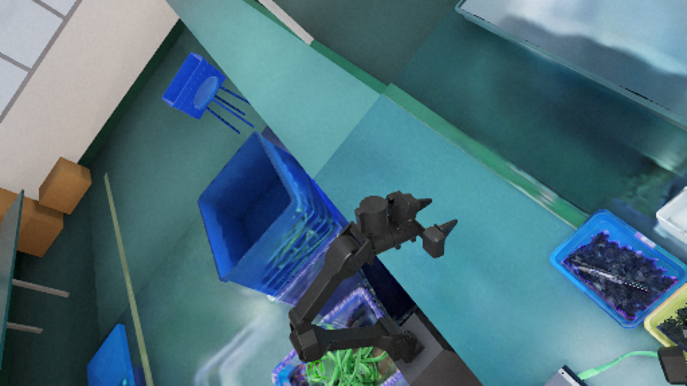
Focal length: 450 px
[INFO] farther object (the blue tray at (646, 244) | the blue crate at (275, 201)): blue crate
[INFO] farther object (pixel (306, 73) | pixel (411, 318)): pixel (306, 73)
[INFO] farther object (the yellow tray at (655, 316) | pixel (309, 239)): pixel (309, 239)
